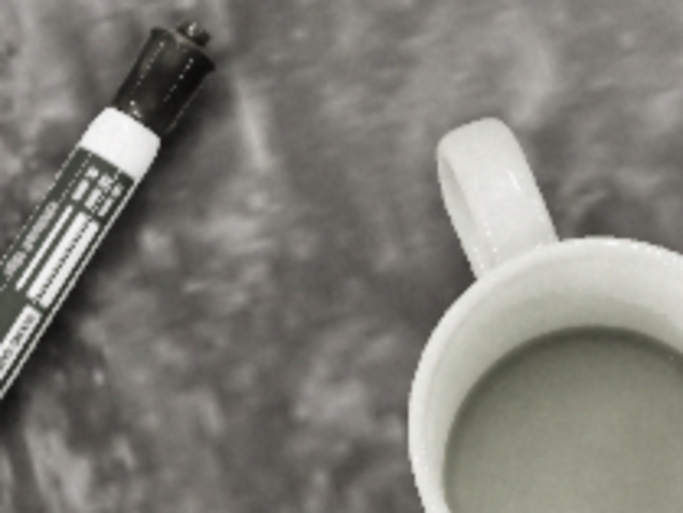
**Question:** Taking depth into account, what's the distance between the surface at x=449, y=374 and the surface at x=76, y=223? Use cm.
**Answer:** Approximately 11.0 centimetres.

**Question:** What's the depth to the surface at x=102, y=148? Use cm.
**Answer:** Approximately 95.9 centimetres.

**Question:** How far does the camera sit from the surface at x=76, y=223? Use cm.
**Answer:** Approximately 95.6 centimetres.

